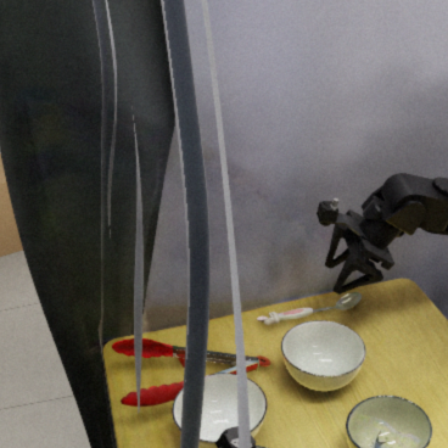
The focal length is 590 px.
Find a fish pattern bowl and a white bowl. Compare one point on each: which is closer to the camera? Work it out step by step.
Fish pattern bowl: at (385, 423), depth ~ 76.7 cm
White bowl: at (308, 358), depth ~ 90.4 cm
Compare the depths: 76.7 < 90.4
Closer to the camera: fish pattern bowl
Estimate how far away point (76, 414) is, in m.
1.93
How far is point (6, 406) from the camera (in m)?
2.00
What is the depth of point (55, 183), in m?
0.89
